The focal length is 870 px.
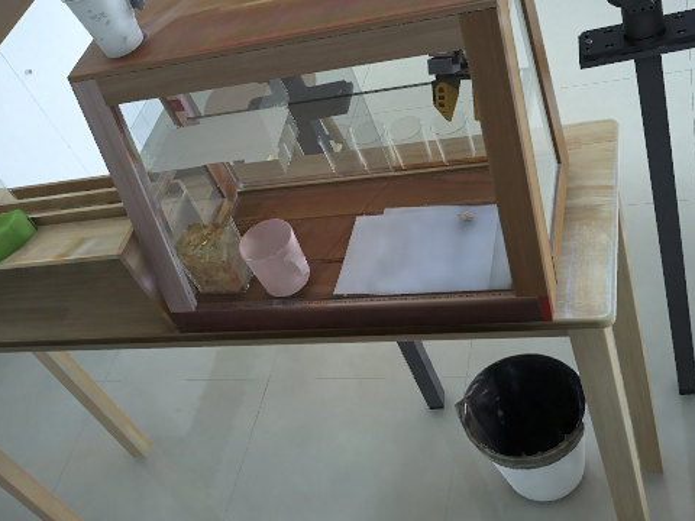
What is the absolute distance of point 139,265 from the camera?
126.9 centimetres

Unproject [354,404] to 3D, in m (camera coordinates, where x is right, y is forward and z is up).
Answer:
(0.018, 2.410, -0.398)

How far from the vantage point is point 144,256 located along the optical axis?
1279 millimetres

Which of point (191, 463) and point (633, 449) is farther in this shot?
point (191, 463)

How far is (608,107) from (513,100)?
6.711 feet

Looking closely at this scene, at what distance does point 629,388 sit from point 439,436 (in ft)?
2.03

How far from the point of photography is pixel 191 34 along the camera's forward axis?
110.0cm

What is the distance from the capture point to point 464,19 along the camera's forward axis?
93.9cm

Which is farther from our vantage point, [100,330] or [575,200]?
[100,330]

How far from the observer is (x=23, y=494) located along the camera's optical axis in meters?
2.08

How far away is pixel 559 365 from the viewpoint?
1955 mm

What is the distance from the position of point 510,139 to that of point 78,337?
798 millimetres

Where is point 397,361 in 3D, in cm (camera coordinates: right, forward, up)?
(14.1, 246.2, -28.4)

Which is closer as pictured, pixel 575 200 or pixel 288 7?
pixel 288 7

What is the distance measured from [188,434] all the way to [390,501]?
2.235 ft

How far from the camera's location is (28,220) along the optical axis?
1.33 meters

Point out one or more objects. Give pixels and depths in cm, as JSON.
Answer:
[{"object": "bin", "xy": [523, 416], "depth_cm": 210.9}, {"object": "wooden rack", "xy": [58, 216], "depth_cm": 132.3}]

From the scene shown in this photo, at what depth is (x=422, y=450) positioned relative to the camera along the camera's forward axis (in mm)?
2239
